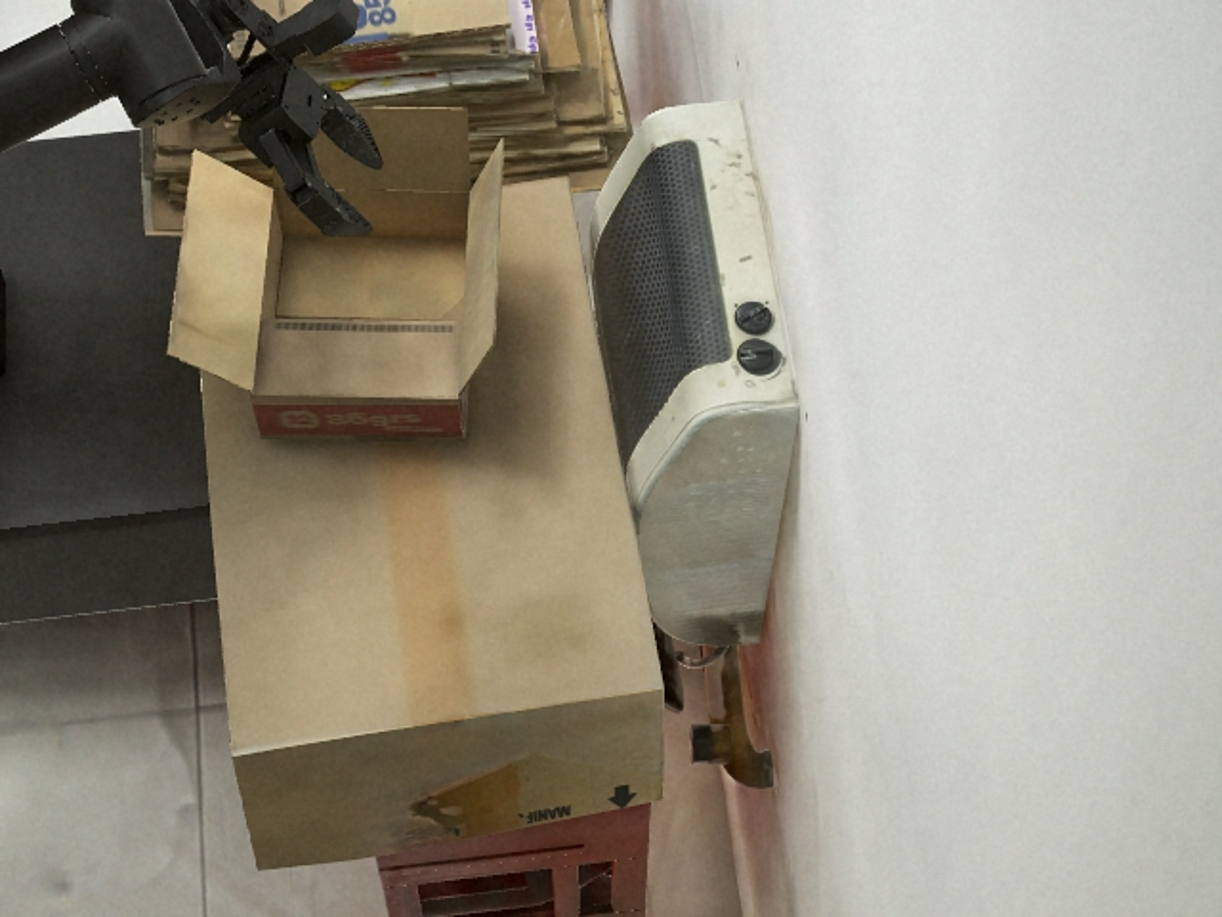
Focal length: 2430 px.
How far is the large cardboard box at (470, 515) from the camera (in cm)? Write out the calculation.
True size: about 39.9 cm
Endpoints: (213, 562), (627, 487)
Size in the image = sqrt((627 - 213)^2 + (562 - 487)^2) = 421 px
Distance = focal length * true size / size in the image = 2430 * 39.9 / 421 = 230.3 cm
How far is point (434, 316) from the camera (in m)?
2.432
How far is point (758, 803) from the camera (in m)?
2.719
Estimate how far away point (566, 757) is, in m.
2.293
